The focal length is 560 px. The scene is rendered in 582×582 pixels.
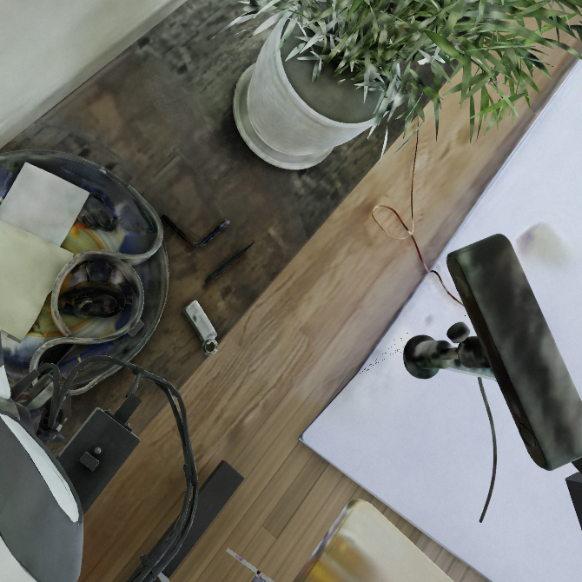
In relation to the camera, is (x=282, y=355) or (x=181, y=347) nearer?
(x=181, y=347)

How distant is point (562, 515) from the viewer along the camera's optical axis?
6.328 ft

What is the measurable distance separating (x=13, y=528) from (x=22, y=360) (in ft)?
1.373

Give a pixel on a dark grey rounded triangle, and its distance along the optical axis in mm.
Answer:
(103, 218), 667 mm

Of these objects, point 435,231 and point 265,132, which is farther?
point 435,231

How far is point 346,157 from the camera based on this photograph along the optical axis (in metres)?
0.852

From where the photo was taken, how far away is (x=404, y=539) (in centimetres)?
85.9

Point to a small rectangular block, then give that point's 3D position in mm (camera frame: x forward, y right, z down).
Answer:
[200,321], at (702, -116, 39)

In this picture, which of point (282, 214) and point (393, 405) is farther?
point (393, 405)

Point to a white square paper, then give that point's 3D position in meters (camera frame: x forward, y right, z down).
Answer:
[29,208], at (0.630, -0.304, -0.096)

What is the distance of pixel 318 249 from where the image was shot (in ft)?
5.516

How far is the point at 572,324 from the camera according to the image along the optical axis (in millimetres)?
2068

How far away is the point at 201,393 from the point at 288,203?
0.817 meters

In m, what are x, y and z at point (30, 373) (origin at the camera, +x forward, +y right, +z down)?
(0.404, -0.193, 0.062)

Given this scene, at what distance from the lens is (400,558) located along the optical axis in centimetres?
85.1

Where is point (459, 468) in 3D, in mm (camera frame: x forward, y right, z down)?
(1780, 514, 547)

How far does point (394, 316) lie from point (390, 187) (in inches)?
16.42

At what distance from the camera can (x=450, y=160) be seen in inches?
76.56

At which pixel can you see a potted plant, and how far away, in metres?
[347, 83], 0.676 metres

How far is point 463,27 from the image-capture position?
1.839 ft

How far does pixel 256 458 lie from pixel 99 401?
0.926 m
